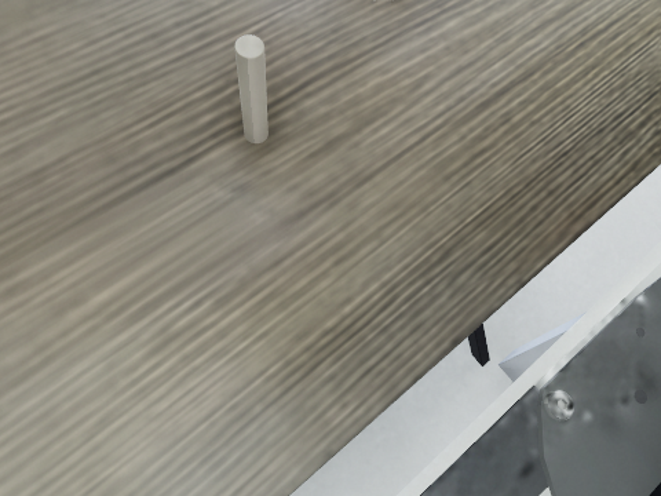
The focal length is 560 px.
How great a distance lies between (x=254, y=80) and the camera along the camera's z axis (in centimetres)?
17.2

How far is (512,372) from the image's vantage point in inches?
34.93

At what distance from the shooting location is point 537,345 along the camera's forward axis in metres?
0.76

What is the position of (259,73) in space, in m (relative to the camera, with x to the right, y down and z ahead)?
(-0.022, -0.053, 0.171)

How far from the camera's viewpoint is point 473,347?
898 millimetres

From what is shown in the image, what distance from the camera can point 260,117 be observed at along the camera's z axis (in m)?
0.19

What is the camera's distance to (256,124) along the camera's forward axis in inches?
7.65

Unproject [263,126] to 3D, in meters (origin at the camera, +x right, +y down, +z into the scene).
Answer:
(-0.023, -0.043, 0.197)

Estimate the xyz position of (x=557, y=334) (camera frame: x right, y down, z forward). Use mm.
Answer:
(297, 112, 716)

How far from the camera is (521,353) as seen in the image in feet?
2.70

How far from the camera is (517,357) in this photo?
2.759 ft

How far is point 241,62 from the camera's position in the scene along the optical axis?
166 mm
